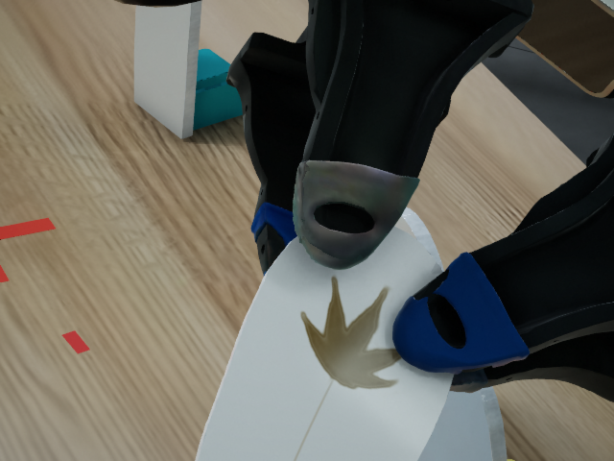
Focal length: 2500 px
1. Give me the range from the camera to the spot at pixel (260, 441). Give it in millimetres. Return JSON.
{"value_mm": 640}
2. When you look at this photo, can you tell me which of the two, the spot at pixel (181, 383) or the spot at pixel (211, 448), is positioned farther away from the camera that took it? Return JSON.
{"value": "spot at pixel (181, 383)"}
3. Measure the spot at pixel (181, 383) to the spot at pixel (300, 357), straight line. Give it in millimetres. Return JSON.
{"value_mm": 350}
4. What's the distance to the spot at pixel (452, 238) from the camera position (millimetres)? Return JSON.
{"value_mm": 1092}
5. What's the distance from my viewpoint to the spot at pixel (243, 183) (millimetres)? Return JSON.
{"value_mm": 1129}
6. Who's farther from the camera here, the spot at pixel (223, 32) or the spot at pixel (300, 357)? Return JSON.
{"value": "spot at pixel (223, 32)"}
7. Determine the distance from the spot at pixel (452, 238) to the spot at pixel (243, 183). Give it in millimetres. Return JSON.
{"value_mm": 103}
